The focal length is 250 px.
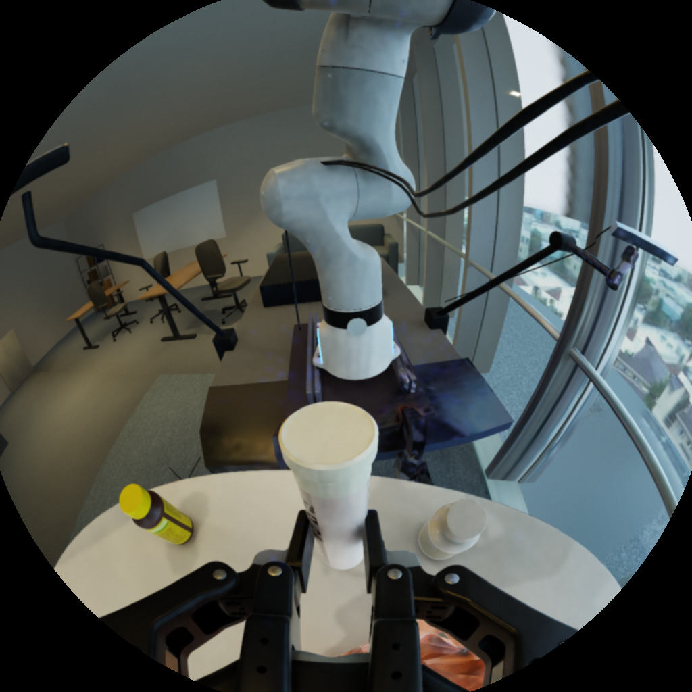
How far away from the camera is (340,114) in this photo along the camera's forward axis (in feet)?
0.67

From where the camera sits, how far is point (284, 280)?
0.86 meters

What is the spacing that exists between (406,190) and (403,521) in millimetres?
363

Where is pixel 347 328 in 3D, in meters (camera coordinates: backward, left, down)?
(-0.433, -0.002, -0.029)

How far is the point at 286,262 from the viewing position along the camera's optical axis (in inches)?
41.43

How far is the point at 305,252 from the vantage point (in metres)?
1.18

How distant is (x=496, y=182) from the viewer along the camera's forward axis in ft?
0.21

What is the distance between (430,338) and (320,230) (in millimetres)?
468

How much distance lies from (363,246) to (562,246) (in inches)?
15.94

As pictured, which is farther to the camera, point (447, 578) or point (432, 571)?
point (432, 571)

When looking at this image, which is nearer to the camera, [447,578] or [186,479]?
[447,578]

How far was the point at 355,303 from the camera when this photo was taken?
40.6 cm

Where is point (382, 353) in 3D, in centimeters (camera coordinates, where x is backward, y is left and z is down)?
(-48.2, -6.9, 1.5)

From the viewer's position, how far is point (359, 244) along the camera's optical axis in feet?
1.23

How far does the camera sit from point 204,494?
0.28m

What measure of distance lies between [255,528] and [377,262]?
421 mm

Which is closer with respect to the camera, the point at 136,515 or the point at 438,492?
the point at 136,515

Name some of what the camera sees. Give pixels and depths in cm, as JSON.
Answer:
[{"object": "small tube", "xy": [334, 522], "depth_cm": 8.1}, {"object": "yellow-capped bottle", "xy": [164, 523], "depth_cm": 18.0}]
